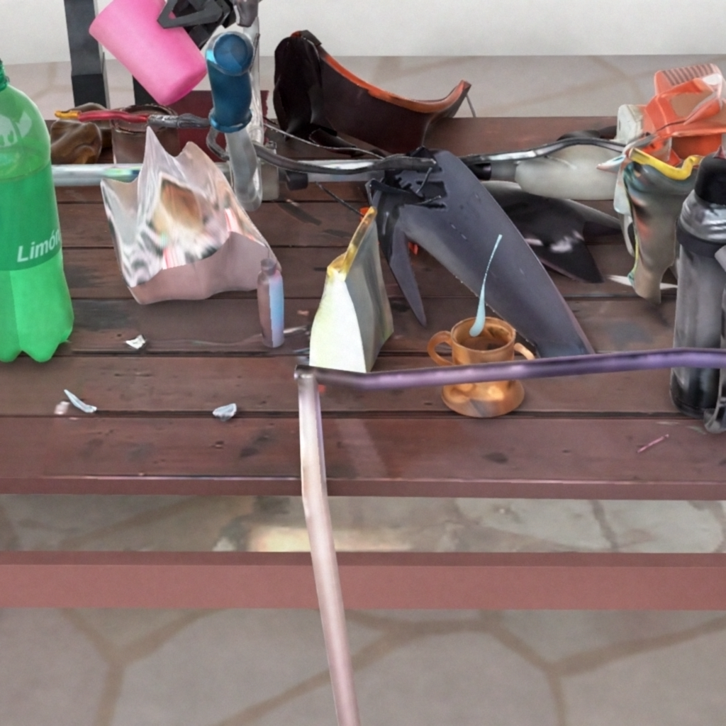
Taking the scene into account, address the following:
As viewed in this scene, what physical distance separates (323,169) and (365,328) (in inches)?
10.06

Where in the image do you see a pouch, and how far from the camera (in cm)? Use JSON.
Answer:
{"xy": [346, 307], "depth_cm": 207.2}

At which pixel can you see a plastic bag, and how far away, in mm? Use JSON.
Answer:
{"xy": [156, 239], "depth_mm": 2252}

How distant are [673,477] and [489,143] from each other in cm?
71.7

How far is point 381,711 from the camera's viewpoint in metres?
2.840

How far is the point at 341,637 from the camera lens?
2.006m

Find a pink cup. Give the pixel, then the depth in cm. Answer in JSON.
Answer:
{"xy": [165, 54], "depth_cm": 250.4}

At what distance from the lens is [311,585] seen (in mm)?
2589

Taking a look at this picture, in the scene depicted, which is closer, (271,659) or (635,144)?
(635,144)

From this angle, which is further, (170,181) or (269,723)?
(269,723)

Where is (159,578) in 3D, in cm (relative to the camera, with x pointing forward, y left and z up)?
(259.2, 25.7, -27.1)

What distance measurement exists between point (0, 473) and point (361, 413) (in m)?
0.371

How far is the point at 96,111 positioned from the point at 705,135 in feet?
2.352

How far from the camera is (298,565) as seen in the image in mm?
2574

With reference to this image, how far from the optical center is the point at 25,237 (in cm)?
210.5

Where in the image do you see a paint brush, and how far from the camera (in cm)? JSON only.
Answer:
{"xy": [164, 120], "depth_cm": 241.5}

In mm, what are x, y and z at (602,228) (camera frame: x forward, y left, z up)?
(2376, -277, 155)

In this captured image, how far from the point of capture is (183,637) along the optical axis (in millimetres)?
2981

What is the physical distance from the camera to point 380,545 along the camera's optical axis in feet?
10.310

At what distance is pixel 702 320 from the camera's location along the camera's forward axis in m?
2.023

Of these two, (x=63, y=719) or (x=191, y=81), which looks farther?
(x=63, y=719)
